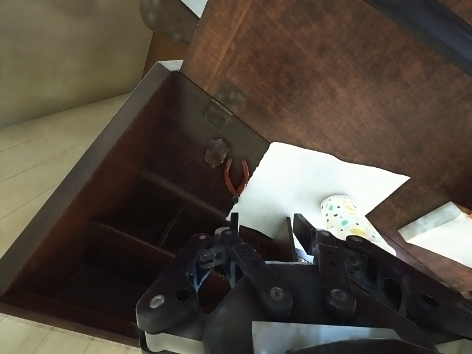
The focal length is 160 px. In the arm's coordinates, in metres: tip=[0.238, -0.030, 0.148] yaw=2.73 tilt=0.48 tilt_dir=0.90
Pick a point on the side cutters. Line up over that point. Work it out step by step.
Side cutters: at (243, 185)
Where the gripper would land: (264, 151)
Error right in the picture ≈ -0.036 m
Error up in the picture ≈ -0.080 m
Picture right, in the arm's axes = (cos(yaw), sin(yaw)) = (cos(2.73), sin(2.73)) = (-0.916, 0.400)
Picture up, in the arm's axes = (-sin(yaw), cos(yaw)) = (-0.400, -0.916)
Move = error right × picture right + error up × picture up = -0.036 × (-0.916, 0.400) + (-0.080) × (-0.400, -0.916) = (0.065, 0.059) m
Goal = tip + move = (0.238, -0.030) + (0.065, 0.059) = (0.303, 0.029) m
Length of the move = √(0.065² + 0.059²) = 0.088 m
Lined up to begin with (within 0.02 m)? 0.088 ≥ 0.02, so no
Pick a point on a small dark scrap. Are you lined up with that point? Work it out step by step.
Small dark scrap: at (216, 149)
Where the gripper would land: (264, 151)
Error right in the picture ≈ -0.088 m
Error up in the picture ≈ 0.000 m
Picture right, in the arm's axes = (cos(yaw), sin(yaw)) = (cos(2.73), sin(2.73)) = (-0.916, 0.400)
Picture up, in the arm's axes = (-sin(yaw), cos(yaw)) = (-0.400, -0.916)
Move = error right × picture right + error up × picture up = -0.088 × (-0.916, 0.400) + 0.000 × (-0.400, -0.916) = (0.081, -0.035) m
Goal = tip + move = (0.238, -0.030) + (0.081, -0.035) = (0.319, -0.065) m
Length of the move = √(0.081² + (-0.035)²) = 0.088 m
Lined up (within 0.02 m)? 0.088 ≥ 0.02, so no
